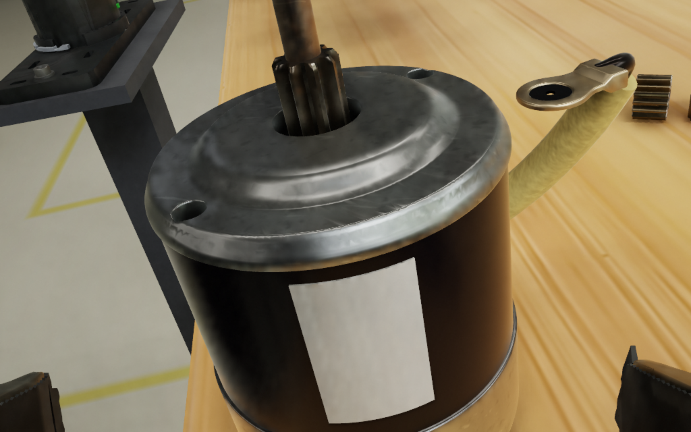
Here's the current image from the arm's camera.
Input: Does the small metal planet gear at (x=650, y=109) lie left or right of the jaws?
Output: right
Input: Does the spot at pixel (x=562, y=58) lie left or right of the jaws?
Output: right
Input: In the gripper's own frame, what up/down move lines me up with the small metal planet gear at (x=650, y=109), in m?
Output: up 0.019 m
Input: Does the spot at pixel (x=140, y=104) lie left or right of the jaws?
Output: left
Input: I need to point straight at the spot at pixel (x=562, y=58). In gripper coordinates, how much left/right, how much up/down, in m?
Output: right 0.117 m, up 0.031 m
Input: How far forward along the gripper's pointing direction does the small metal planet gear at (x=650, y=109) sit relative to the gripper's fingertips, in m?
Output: approximately 0.168 m
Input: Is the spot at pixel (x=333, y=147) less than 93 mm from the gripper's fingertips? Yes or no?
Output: yes
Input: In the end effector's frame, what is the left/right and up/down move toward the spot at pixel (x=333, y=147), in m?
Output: left 0.001 m, up 0.038 m
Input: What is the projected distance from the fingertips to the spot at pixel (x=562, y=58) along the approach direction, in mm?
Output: approximately 254 mm
